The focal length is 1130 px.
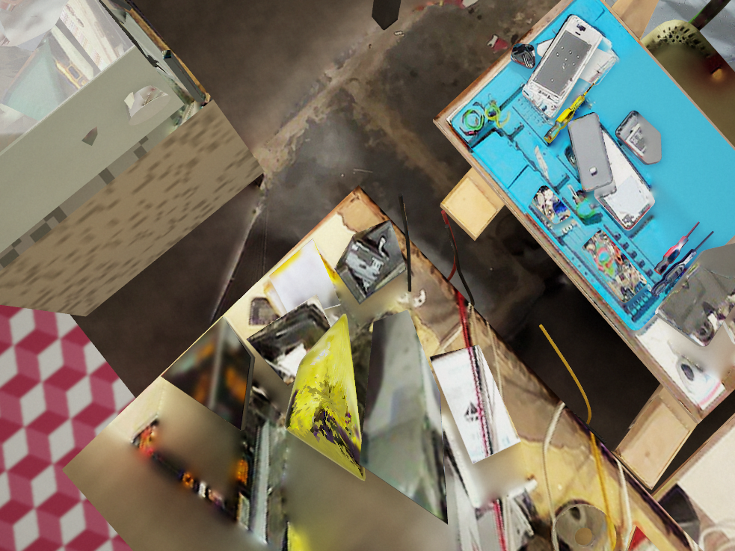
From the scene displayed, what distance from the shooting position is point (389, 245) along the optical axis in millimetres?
1694

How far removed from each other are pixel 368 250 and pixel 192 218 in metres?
0.78

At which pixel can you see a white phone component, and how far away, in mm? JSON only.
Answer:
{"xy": [624, 202], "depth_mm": 1746}

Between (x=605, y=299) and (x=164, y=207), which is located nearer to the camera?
(x=605, y=299)

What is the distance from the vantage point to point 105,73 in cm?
147.9

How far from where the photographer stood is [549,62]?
69.34 inches

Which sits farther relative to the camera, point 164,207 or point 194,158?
point 164,207

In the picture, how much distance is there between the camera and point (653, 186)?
175.3 cm

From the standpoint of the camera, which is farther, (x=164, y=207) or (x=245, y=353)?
(x=164, y=207)

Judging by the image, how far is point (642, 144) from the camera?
1.75m

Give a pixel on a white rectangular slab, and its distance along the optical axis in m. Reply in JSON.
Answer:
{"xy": [479, 431], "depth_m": 1.655}

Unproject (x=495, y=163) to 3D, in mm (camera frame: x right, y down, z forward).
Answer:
(199, -175, 1767)

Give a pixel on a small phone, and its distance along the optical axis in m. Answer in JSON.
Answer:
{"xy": [632, 137], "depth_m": 1.747}

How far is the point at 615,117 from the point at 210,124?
2.172 feet

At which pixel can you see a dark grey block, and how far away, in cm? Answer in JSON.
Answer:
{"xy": [365, 263], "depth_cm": 169.3}

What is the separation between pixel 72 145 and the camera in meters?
1.61

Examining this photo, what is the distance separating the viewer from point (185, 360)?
5.449ft

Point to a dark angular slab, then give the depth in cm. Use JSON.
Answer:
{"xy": [215, 362], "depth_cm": 165.9}

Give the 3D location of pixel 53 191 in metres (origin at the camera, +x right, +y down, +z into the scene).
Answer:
(-0.474, -0.127, 1.711)

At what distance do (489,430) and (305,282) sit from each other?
350 millimetres

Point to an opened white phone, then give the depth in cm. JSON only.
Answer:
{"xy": [541, 83], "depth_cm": 176.1}

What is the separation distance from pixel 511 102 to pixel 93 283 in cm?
95.7

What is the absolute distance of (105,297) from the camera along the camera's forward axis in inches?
95.79
